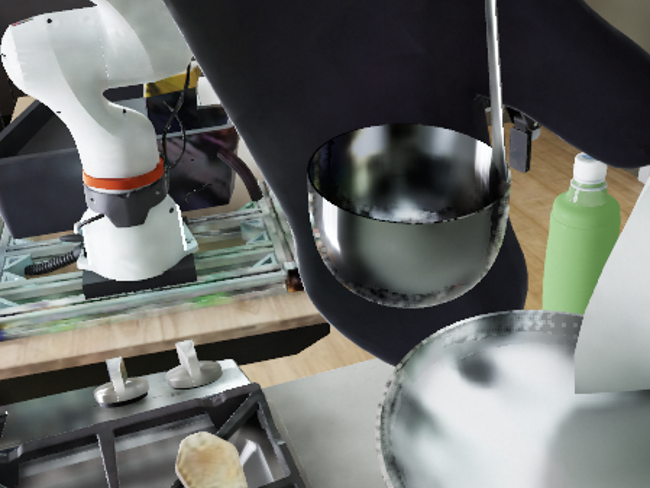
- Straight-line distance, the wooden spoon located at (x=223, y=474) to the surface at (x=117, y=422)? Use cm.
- 13.0 cm
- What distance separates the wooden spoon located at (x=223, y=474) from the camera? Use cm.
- 64.2 cm
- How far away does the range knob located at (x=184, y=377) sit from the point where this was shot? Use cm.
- 78.4 cm
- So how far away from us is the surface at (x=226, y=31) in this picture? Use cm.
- 31.1 cm
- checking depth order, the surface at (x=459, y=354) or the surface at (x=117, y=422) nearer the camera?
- the surface at (x=459, y=354)
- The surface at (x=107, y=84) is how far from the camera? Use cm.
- 110.2 cm
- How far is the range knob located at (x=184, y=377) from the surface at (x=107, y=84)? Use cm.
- 49.6 cm
